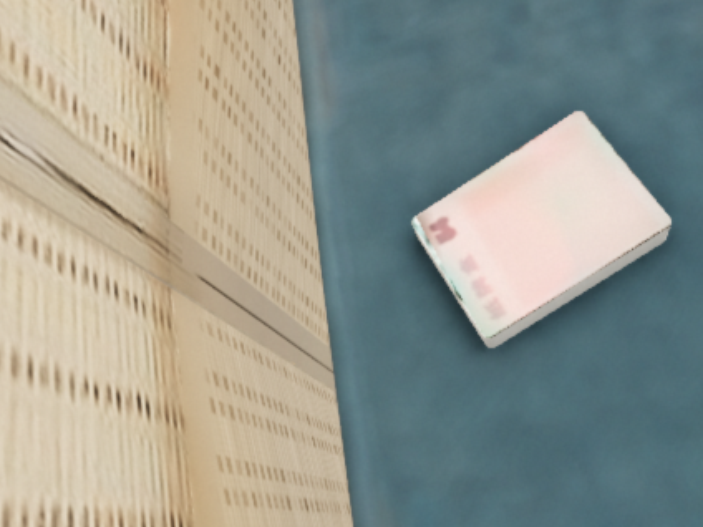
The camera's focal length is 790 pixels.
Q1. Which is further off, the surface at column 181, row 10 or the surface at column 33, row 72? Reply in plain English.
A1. The surface at column 181, row 10 is the more distant one.

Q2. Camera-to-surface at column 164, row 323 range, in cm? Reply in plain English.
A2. I'd estimate 54.2 centimetres.

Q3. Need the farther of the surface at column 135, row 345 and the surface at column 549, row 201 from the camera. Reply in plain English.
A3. The surface at column 135, row 345 is the more distant one.

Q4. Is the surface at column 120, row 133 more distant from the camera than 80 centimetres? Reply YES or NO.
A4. NO

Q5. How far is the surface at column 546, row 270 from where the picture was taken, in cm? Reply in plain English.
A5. The surface at column 546, row 270 sits about 27.4 centimetres away.

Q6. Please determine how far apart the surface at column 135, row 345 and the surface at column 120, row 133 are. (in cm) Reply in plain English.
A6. It's about 14.7 centimetres.

